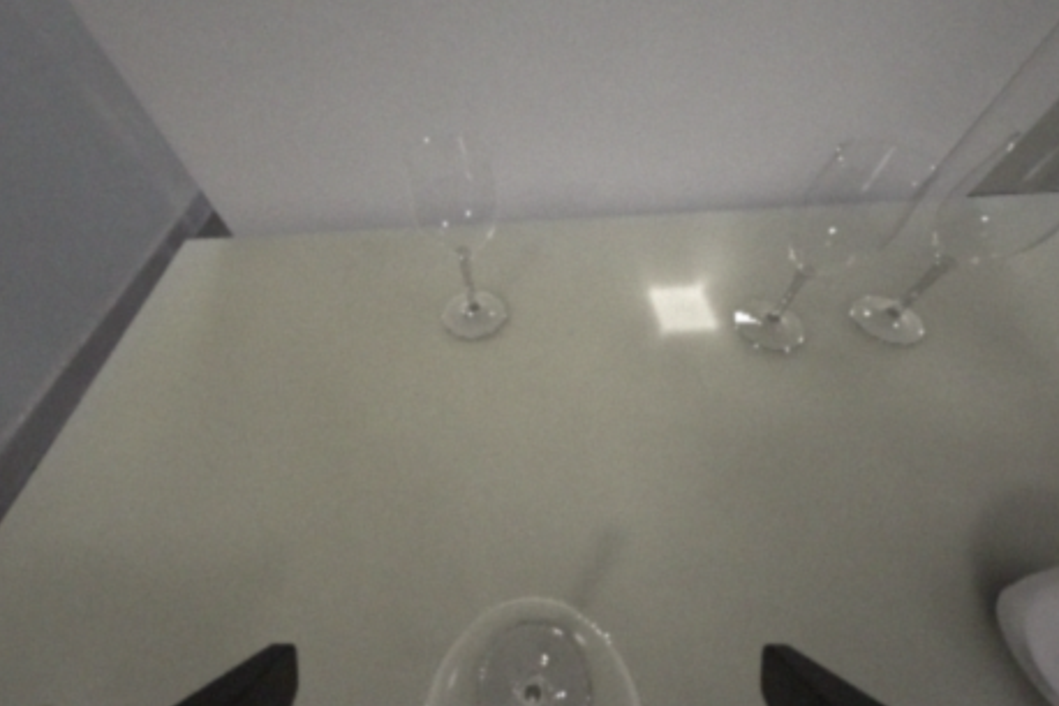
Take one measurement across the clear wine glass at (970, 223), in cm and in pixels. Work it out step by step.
Physical size ≈ 5.1 cm
Opposite edges: (946, 196), (1002, 258)
Size in pixels = √((1002 - 946)² + (258 - 196)²) = 84 px
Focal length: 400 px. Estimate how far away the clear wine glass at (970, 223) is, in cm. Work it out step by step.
Depth = focal length · physical size / size in pixels = 400 · 5.1 / 84 = 24.3 cm
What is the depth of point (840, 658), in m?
0.203
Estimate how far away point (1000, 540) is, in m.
0.235
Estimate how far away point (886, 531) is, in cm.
23.9
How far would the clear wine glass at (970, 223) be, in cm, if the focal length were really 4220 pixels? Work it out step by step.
Depth = focal length · physical size / size in pixels = 4220 · 5.1 / 84 = 256.2 cm
